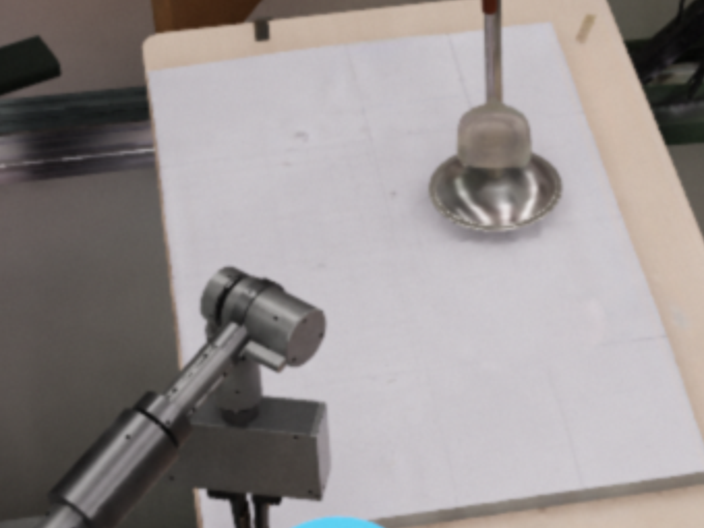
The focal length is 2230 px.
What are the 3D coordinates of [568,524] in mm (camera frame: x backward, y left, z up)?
(-2188, -212, -256)

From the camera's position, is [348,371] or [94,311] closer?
[348,371]

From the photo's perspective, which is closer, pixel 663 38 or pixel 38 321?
pixel 38 321

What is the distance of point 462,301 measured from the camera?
7.913 feet

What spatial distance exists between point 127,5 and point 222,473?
2158mm

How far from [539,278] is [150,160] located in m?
1.373

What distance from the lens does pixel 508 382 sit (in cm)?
231.4

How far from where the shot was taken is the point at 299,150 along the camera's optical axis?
8.621 ft

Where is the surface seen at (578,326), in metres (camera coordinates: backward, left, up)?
(-2.372, -0.242, -0.066)

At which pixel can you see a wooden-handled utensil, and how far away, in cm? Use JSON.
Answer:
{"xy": [495, 143], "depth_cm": 243.3}

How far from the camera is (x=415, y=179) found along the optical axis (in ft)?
8.449

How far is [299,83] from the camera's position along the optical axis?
107.37 inches

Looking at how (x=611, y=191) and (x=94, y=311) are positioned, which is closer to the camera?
(x=611, y=191)

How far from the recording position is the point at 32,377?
3330 millimetres

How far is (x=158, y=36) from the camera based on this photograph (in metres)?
2.853

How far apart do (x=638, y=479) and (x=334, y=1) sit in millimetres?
1980

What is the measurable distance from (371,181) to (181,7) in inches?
49.27

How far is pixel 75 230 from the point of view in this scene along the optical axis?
358.0 cm
